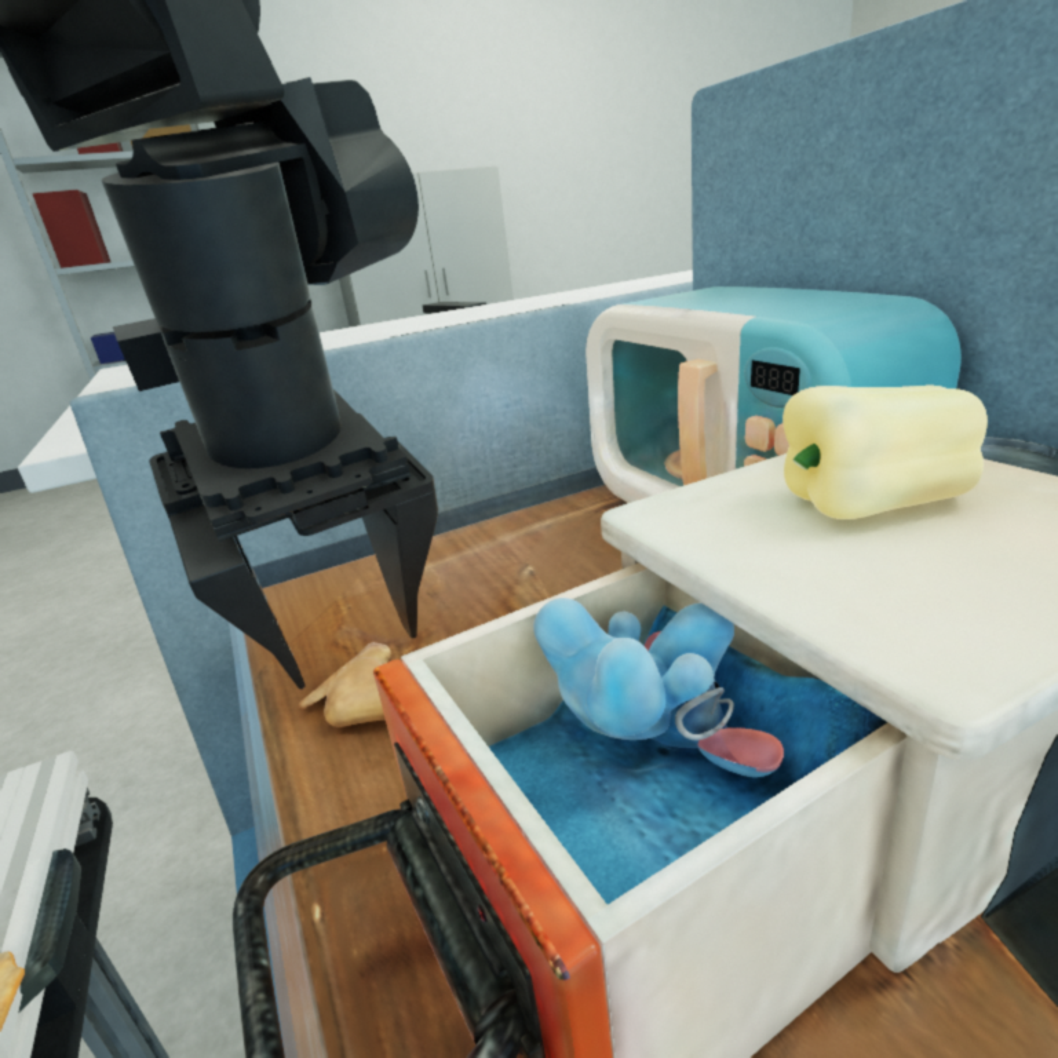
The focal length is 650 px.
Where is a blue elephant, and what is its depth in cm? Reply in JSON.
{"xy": [646, 700], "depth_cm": 18.4}
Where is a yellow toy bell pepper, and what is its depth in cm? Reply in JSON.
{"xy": [887, 453], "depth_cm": 20.8}
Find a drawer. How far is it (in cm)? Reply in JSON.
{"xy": [700, 963], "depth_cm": 14.1}
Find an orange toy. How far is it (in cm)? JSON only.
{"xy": [353, 707], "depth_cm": 30.1}
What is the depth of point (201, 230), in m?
0.210
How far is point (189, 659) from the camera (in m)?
0.465
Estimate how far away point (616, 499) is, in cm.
52.6
